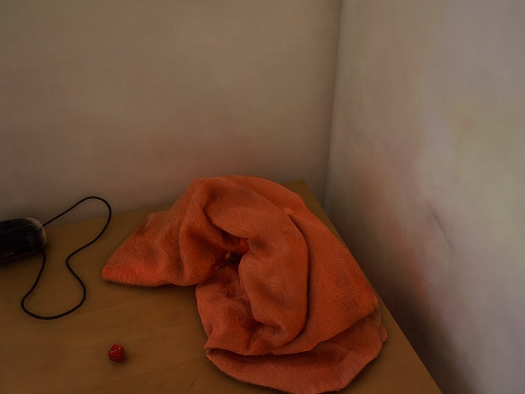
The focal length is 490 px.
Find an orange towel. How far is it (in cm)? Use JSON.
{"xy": [319, 299], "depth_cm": 61.3}
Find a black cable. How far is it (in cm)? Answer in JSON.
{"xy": [78, 306], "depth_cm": 67.1}
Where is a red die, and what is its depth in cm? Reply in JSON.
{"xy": [118, 351], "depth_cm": 62.0}
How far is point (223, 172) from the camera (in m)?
0.92
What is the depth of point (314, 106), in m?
0.90
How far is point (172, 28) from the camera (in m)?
0.74
